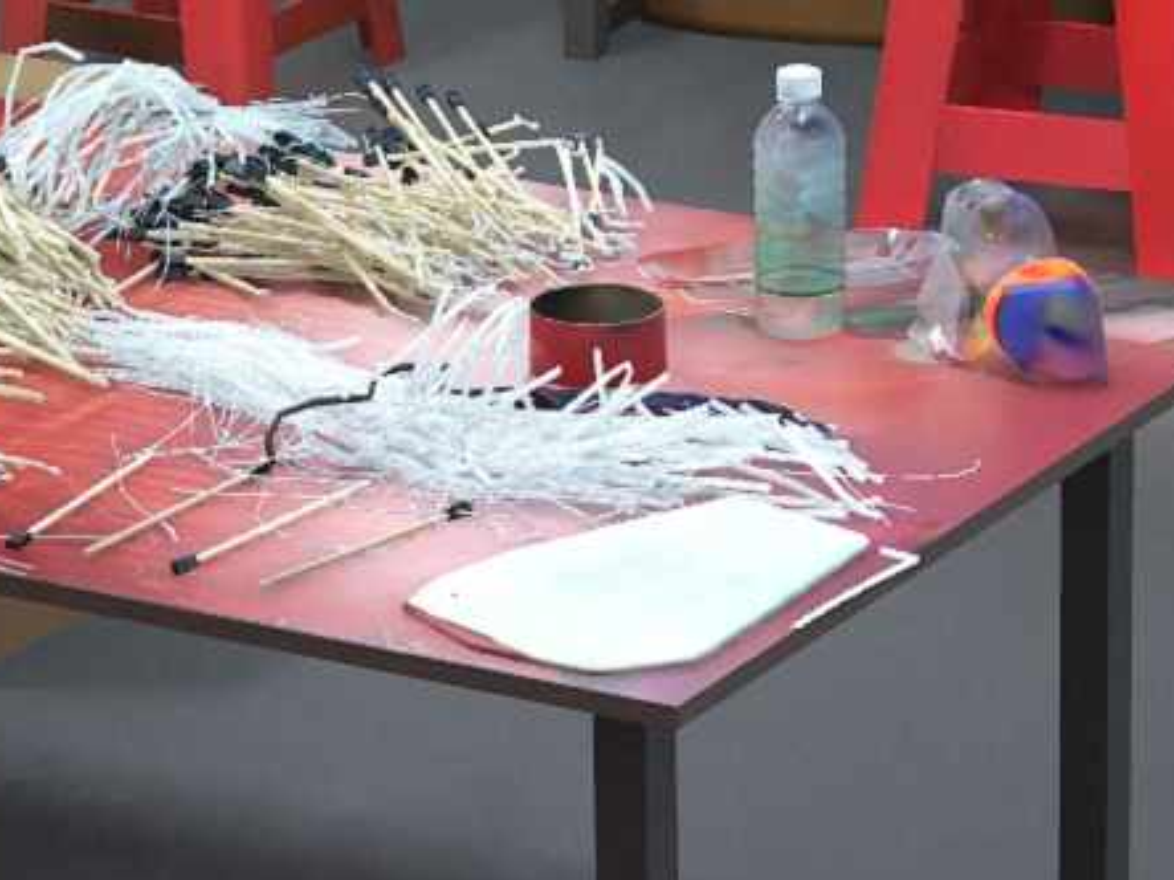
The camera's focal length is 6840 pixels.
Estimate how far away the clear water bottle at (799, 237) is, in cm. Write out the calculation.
Physical size ≈ 17.9 cm
Edge pixels: (799, 98), (799, 341)
Size in pixels = 341 − 98 = 243 px
Distance from the camera = focal length × physical size ÷ size in pixels = 6840 × 17.9 ÷ 243 = 503.9 cm
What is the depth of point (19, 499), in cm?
468.0
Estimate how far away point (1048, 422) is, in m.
4.808
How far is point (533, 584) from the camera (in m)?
4.489
